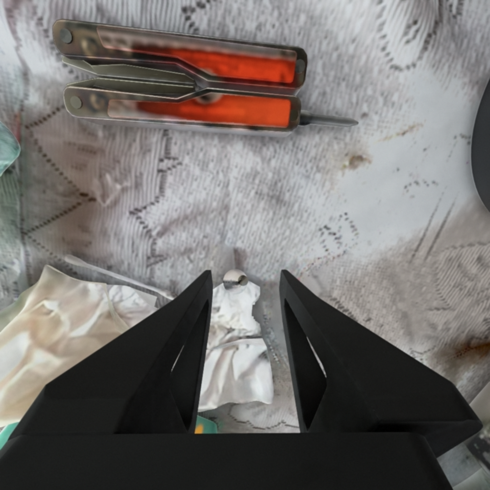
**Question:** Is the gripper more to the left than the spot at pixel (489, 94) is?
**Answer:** Yes.

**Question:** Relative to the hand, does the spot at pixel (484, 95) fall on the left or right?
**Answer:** Right.

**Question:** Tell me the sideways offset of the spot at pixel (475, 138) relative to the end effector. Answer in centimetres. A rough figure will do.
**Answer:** Right: 12 centimetres.

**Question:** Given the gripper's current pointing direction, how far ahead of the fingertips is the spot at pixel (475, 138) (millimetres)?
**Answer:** 35 millimetres.

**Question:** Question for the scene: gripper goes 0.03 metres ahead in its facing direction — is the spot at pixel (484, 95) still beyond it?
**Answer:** Yes.

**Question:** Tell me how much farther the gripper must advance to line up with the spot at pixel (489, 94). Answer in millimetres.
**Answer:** 39 millimetres.

